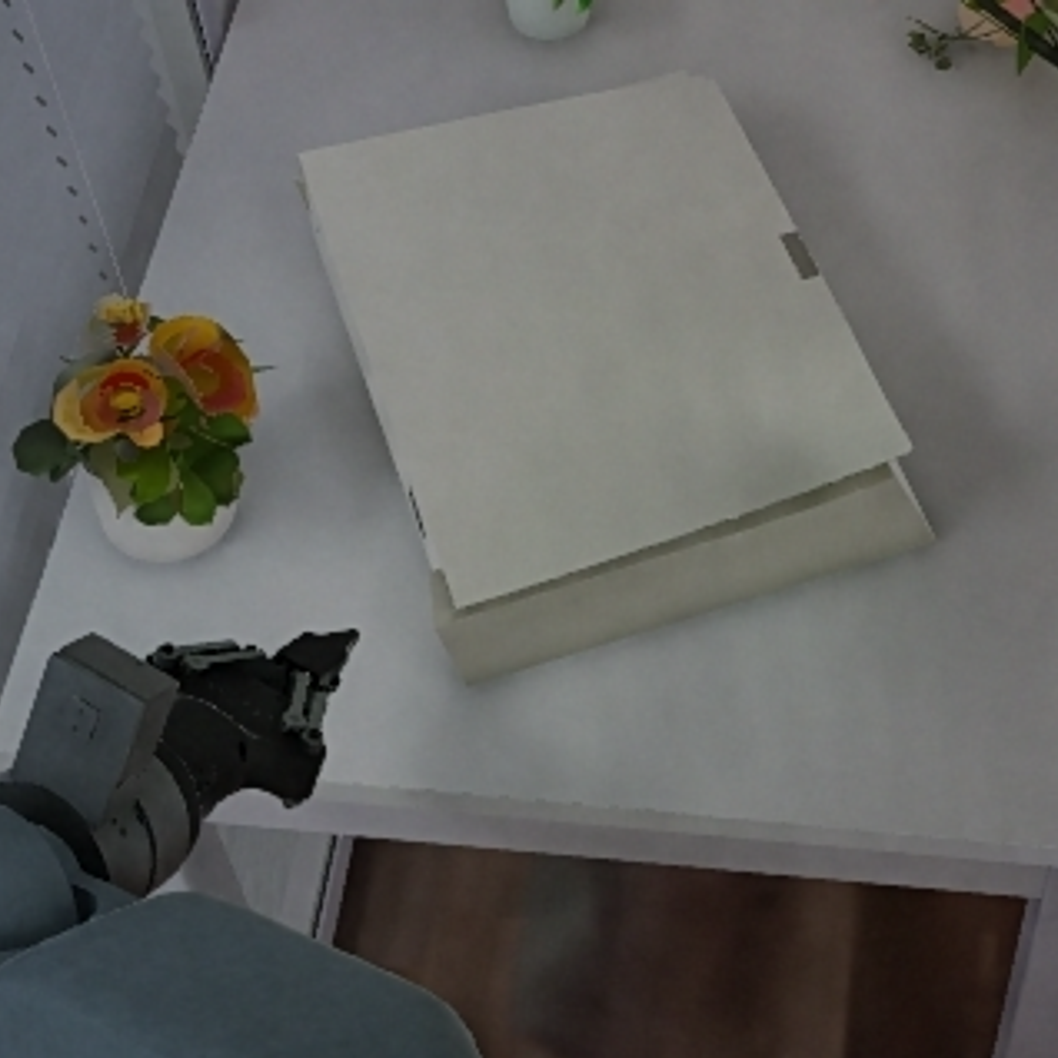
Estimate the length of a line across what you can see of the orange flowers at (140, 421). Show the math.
Physical size ≈ 10.2 cm
Edges: (58, 376), (244, 479)
Size in the image = sqrt((244 - 58)^2 + (479 - 376)^2) = 213 px
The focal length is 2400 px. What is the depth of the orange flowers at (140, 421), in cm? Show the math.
Distance from the camera = focal length * physical size / size in the image = 2400 * 10.2 / 213 = 114.9 cm
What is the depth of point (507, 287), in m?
1.267
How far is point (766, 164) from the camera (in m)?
1.424
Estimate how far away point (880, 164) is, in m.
1.426
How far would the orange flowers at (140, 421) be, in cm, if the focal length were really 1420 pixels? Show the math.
Distance from the camera = focal length * physical size / size in the image = 1420 * 10.2 / 213 = 68.0 cm
